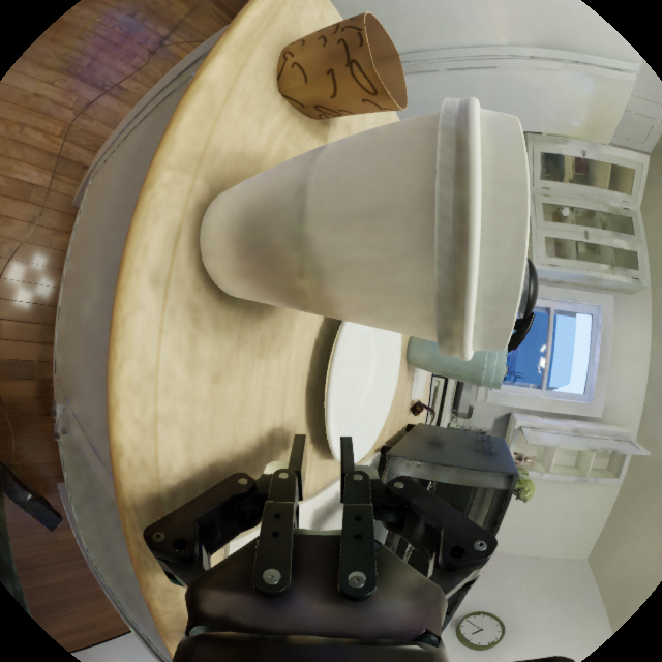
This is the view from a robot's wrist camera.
### How far does the brown coffee sleeve at (329, 73) lie from the point of view of this shot?
11.2 cm

### Please estimate how far the brown coffee sleeve at (329, 73) lies from the spot at pixel (387, 27).
104.8 cm

### The white lid at (493, 198): less than 7 cm from camera? Answer yes or no.
yes

### Could you estimate how far the spot at pixel (322, 217) is from the camera?
7.1 cm

### At what distance from the camera does the spot at pixel (116, 332) appear?
9.0 cm

### How far is the white lid at (493, 198) from the spot at pixel (322, 217)?
4.3 cm

